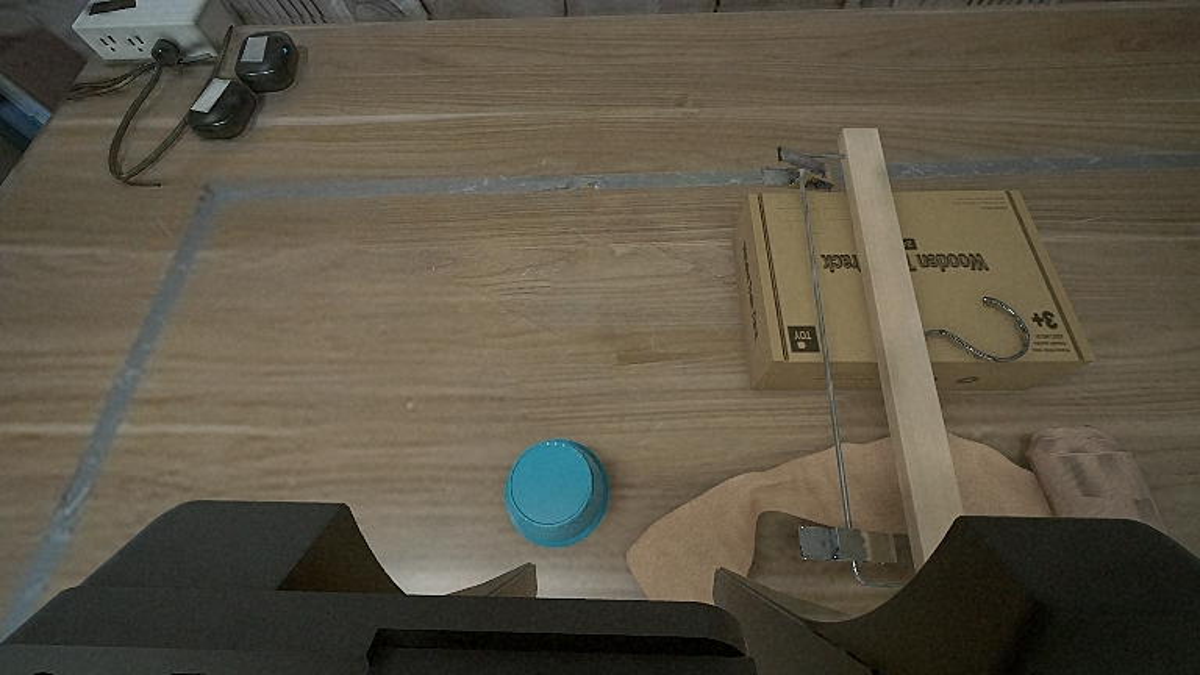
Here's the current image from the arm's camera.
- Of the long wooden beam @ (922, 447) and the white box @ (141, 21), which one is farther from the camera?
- the white box
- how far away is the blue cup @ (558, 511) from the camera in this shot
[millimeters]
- 309 millimeters
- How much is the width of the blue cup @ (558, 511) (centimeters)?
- 7.5 centimeters
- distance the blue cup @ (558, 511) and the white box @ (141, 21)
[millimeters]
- 712 millimeters
